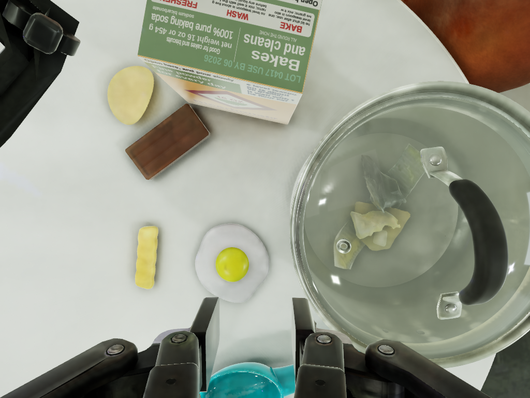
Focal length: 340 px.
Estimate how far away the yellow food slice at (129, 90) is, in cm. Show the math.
True span ≈ 5.0 cm
Edge pixels: (119, 120), (139, 65)
Span in the image = √((139 − 119)² + (120 − 65)²) = 59 px
Distance from the camera = focal length × true span / span in the image = 340 × 5.0 / 59 = 28.8 cm
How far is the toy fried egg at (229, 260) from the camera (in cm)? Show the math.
True span ≈ 6.6 cm
Edge pixels: (203, 238), (259, 285)
Span in the image = √((259 − 203)² + (285 − 238)²) = 73 px
Distance from the camera = focal length × true span / span in the image = 340 × 6.6 / 73 = 30.7 cm
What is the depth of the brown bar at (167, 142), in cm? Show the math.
True span ≈ 6.8 cm
Edge pixels: (136, 166), (199, 118)
Span in the image = √((199 − 136)² + (166 − 118)²) = 79 px
Distance from the camera = focal length × true span / span in the image = 340 × 6.8 / 79 = 29.3 cm
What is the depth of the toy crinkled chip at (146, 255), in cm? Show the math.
True span ≈ 5.6 cm
Edge pixels: (144, 288), (148, 226)
Span in the image = √((148 − 144)² + (288 − 226)²) = 62 px
Distance from the camera = focal length × true span / span in the image = 340 × 5.6 / 62 = 30.7 cm
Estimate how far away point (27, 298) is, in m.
0.31
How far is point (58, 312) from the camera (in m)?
0.31
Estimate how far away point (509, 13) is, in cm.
25.1
